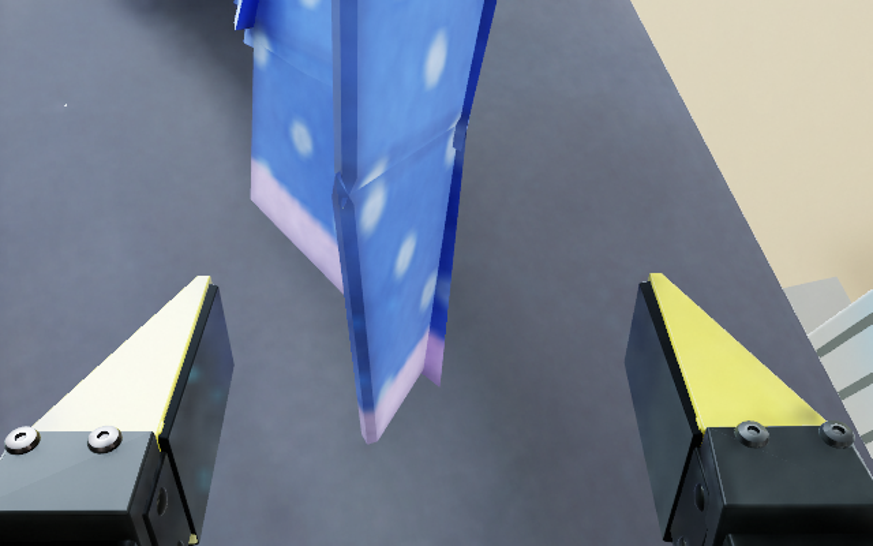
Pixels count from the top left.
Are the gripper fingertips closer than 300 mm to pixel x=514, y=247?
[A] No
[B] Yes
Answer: B
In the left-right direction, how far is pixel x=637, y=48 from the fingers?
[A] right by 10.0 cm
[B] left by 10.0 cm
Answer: A
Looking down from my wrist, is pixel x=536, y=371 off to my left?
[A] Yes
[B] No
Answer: B
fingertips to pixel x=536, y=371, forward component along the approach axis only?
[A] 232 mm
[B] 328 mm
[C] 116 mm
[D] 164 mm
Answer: C
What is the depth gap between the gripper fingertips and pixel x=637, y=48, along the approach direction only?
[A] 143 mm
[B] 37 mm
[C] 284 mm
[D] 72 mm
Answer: C
